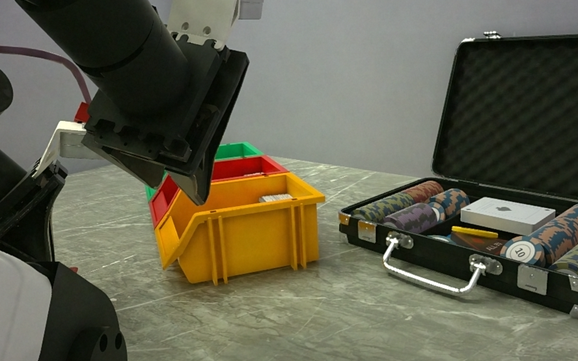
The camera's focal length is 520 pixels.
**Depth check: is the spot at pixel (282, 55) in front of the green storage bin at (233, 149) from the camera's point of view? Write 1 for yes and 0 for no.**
0

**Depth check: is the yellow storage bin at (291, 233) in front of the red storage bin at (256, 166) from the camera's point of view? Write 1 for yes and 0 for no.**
1

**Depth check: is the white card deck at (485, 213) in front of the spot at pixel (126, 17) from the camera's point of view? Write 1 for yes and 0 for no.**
0

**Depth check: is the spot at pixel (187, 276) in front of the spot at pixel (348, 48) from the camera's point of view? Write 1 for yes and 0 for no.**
1

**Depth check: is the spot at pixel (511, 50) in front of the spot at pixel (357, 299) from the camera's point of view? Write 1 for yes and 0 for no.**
0

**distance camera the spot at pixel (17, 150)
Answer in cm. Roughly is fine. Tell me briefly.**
The distance from the camera to the spot at pixel (17, 150) is 105 cm.

